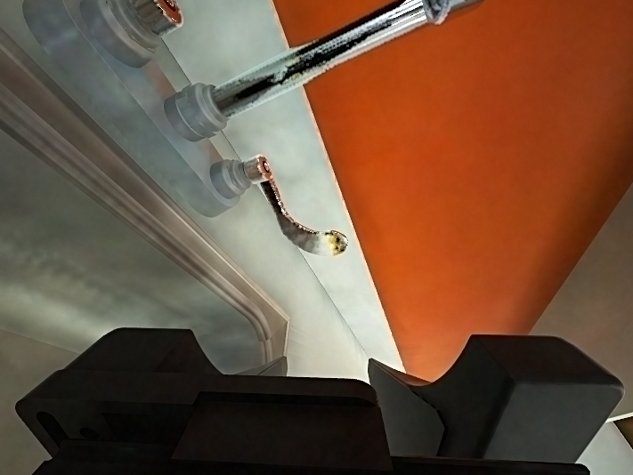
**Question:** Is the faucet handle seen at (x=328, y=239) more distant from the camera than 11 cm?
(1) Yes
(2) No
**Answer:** (1)

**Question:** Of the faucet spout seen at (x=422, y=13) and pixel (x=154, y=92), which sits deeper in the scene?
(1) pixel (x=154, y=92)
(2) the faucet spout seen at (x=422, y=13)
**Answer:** (1)

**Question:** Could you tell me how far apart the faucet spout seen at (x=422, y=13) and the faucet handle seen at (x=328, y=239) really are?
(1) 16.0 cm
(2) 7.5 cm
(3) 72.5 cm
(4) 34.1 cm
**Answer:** (1)

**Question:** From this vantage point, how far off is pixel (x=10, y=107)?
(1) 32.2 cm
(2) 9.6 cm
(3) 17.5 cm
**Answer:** (2)

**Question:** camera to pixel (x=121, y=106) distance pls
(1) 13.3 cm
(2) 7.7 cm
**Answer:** (1)

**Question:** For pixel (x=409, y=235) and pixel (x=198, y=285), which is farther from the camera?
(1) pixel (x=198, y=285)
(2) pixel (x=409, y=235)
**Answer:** (2)

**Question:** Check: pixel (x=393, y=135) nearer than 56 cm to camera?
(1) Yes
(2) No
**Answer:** (1)

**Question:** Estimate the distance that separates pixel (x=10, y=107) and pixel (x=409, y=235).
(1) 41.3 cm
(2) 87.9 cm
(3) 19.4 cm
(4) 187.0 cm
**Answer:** (1)

